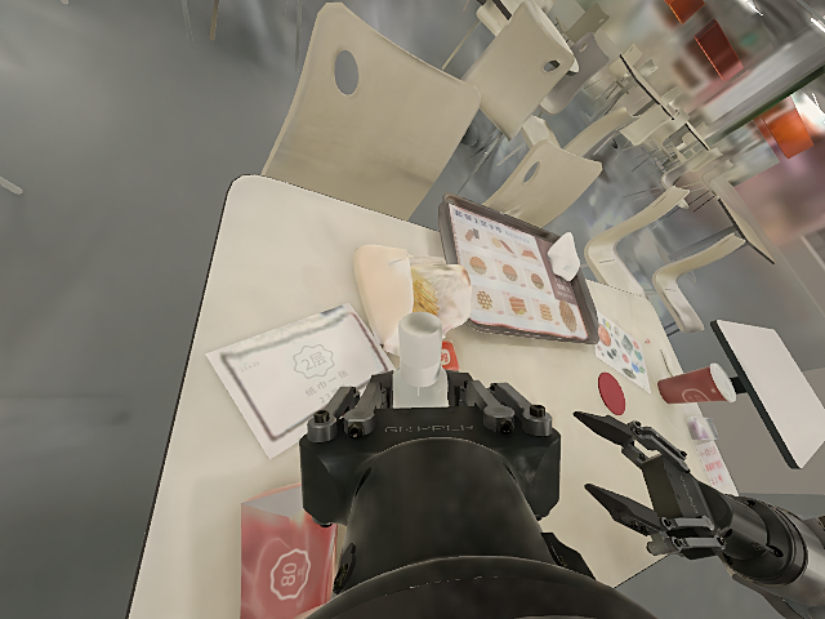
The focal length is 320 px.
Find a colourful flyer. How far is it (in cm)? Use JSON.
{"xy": [609, 346], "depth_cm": 76.4}
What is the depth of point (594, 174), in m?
0.955
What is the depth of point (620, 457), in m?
0.622
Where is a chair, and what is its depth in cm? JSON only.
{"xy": [609, 274], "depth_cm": 178.4}
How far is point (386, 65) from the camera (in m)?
0.581
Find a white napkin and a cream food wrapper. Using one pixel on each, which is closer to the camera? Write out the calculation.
White napkin: at (567, 253), depth ~ 75.7 cm
Cream food wrapper: at (384, 308), depth ~ 41.5 cm
Compare the depths: 41.5 < 75.7
Answer: cream food wrapper
